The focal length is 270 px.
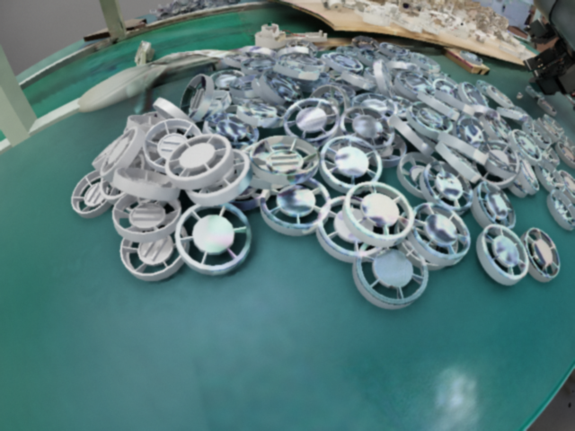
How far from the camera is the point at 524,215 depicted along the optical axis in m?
0.148

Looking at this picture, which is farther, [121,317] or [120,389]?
[121,317]

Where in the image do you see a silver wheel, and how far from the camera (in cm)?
[545, 249], 12.3 cm

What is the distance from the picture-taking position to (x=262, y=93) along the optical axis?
0.636 feet

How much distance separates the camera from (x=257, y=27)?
1.432 ft

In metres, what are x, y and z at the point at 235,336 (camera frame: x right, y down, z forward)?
(-0.023, 0.054, 0.112)

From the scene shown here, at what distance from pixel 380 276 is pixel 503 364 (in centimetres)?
8.9

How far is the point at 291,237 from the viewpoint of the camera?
0.142 meters

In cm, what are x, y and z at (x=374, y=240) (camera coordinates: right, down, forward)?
(4.2, 1.2, 12.5)

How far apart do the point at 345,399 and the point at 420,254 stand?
3.15 inches

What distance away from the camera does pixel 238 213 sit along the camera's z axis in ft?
0.453

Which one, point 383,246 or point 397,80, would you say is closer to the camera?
point 383,246

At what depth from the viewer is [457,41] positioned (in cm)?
32.9

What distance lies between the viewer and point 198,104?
186mm

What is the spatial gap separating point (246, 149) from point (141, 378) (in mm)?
141

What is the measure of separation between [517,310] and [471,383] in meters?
0.056

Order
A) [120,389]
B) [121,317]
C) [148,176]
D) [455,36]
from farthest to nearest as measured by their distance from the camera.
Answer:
1. [455,36]
2. [148,176]
3. [121,317]
4. [120,389]

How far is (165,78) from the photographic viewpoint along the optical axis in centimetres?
25.0
